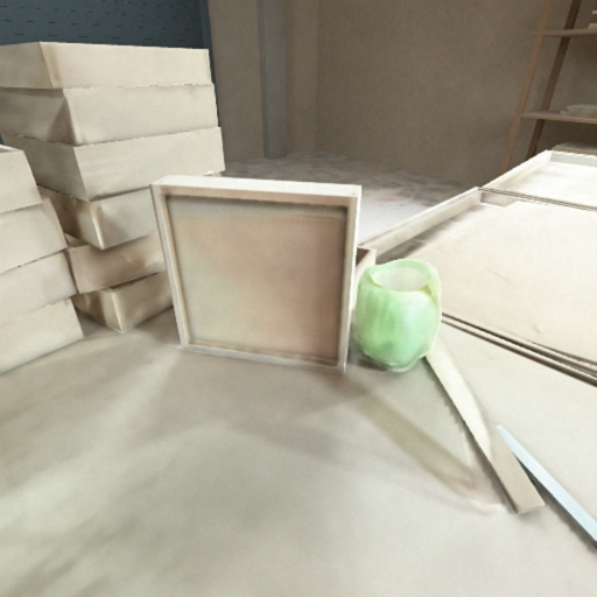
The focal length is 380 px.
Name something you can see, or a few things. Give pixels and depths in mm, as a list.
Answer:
- wooden box [247,254]: 398 mm
- pale blue strip [547,485]: 313 mm
- green cup [399,306]: 392 mm
- flat wooden stick [458,386]: 406 mm

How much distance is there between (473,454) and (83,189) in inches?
18.75

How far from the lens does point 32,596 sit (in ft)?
0.83

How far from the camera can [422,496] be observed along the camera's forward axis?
0.31 meters

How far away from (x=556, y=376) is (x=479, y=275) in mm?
282

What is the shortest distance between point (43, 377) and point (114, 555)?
241 mm

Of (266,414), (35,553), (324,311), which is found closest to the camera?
(35,553)

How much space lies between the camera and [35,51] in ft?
1.17

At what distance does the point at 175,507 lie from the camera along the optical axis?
30.4cm

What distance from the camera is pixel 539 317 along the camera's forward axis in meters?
0.57

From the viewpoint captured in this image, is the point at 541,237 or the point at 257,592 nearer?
the point at 257,592

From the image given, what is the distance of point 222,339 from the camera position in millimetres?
467

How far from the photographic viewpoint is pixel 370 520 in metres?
0.29

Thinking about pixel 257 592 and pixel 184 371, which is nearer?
pixel 257 592

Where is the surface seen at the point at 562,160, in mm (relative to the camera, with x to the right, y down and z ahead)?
(1035, -541, 1497)

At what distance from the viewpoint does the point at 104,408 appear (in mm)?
392

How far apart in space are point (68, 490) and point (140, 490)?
0.196ft

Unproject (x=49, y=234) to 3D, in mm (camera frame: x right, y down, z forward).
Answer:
(-282, -72, 433)
